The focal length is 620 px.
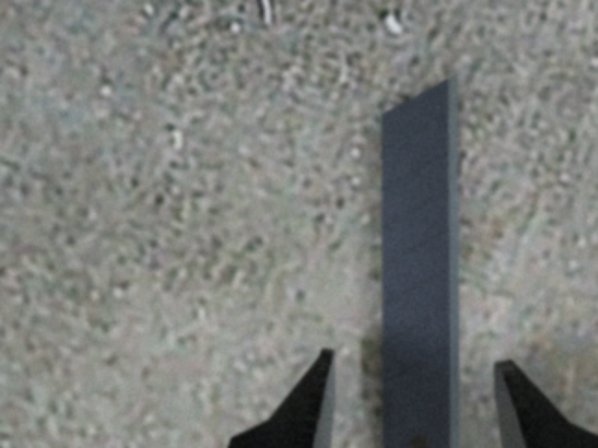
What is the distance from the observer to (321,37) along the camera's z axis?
0.502 ft

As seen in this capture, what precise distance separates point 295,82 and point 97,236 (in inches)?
2.36

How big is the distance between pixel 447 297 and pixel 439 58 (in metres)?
0.06

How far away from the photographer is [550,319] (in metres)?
0.14

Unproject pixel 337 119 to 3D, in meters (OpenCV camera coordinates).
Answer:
(0.010, -0.025, 0.151)

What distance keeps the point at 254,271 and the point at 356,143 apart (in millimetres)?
39

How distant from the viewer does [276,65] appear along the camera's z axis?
0.506ft

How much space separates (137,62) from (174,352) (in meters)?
0.07

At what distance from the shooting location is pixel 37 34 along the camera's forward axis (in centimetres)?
16.4

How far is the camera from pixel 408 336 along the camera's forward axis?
5.64 inches

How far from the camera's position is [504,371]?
11.6 cm

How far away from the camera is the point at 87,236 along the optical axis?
15.9cm

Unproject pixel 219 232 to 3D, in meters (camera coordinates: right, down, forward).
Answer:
(-0.018, 0.002, 0.154)

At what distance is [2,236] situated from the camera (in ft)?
0.53

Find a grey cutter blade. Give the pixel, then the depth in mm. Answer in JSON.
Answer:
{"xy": [432, 117], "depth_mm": 145}
